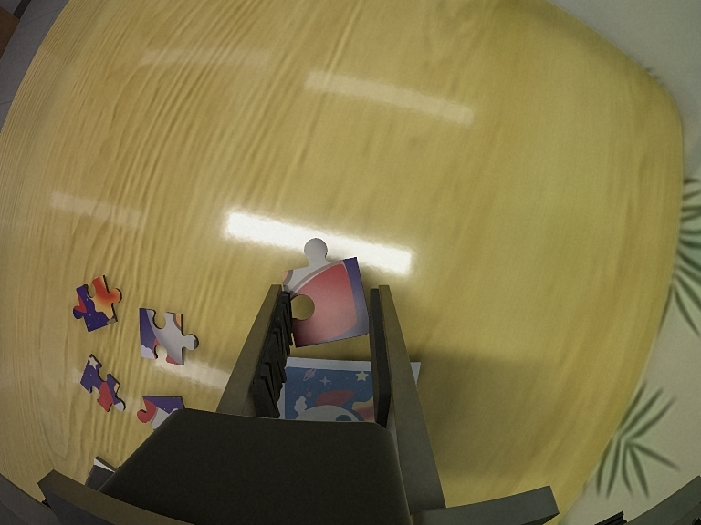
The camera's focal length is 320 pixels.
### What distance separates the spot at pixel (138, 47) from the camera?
15.7 centimeters

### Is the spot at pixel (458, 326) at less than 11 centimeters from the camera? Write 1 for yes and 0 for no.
0

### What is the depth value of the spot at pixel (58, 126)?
15.8 centimeters

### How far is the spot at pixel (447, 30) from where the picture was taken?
15.9 centimeters

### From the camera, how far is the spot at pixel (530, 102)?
16.0 centimeters

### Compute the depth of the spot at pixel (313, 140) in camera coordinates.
16.0 centimeters

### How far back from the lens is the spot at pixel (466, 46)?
15.9 centimeters

